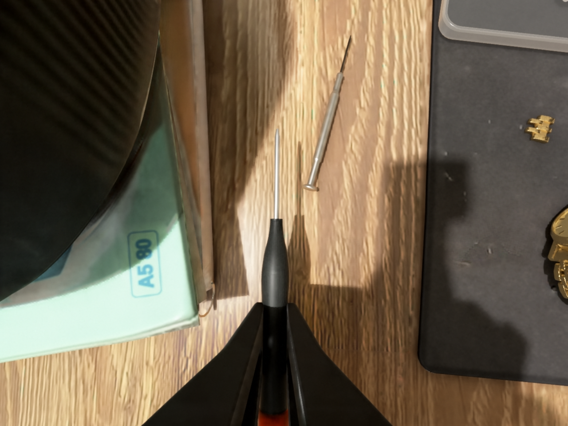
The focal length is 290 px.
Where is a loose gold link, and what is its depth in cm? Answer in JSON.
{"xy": [537, 135], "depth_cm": 11.9}
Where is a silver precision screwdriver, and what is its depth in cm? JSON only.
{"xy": [330, 104], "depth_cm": 12.8}
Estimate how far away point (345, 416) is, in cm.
5.0
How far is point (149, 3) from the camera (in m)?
0.075
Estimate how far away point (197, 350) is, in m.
0.131
